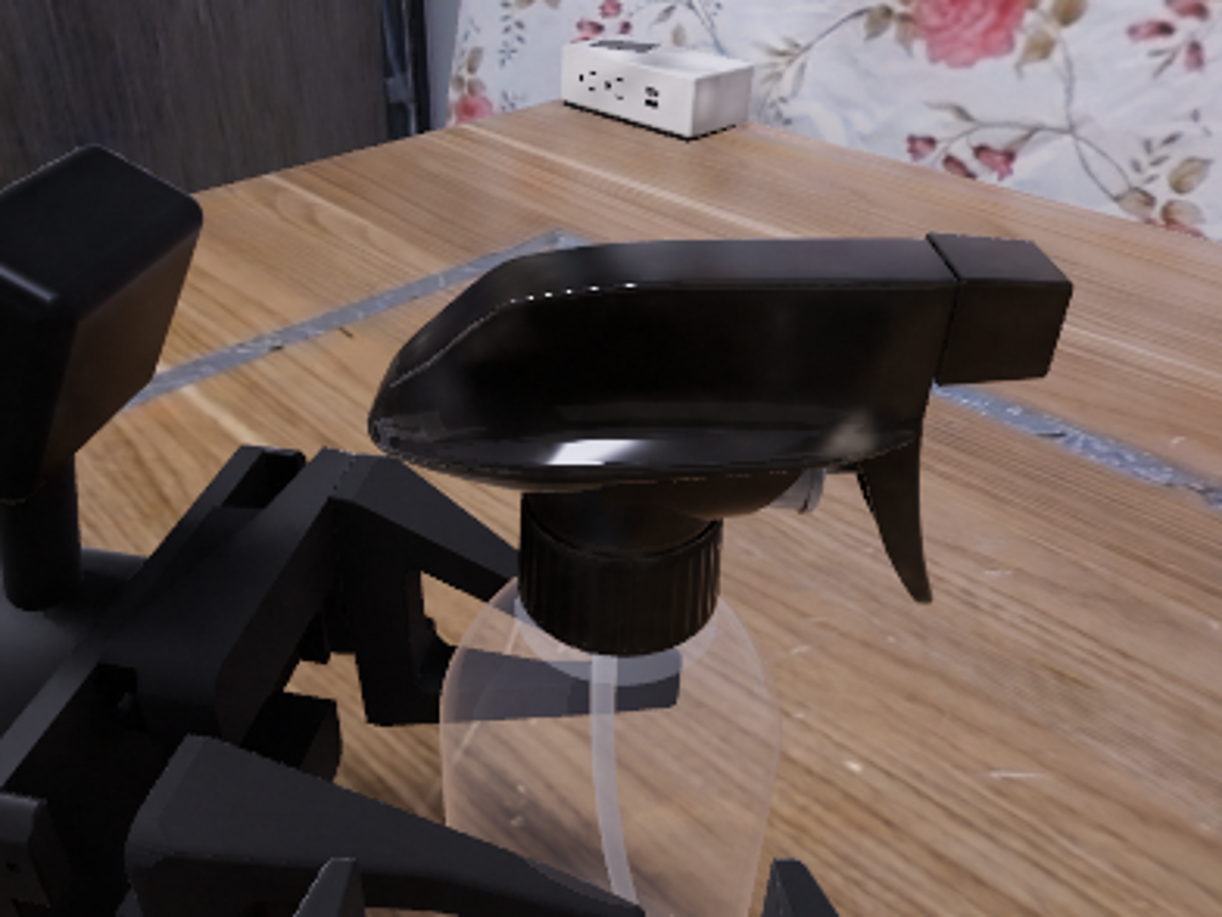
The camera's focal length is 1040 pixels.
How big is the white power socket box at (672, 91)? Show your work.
Actual size ≈ 15.4 cm
Edges: (561, 67), (748, 108)
Size in pixels = √((748 − 561)² + (108 − 67)²) = 191 px
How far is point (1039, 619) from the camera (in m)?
0.34
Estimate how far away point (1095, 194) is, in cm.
65.6
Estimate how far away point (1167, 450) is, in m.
0.43
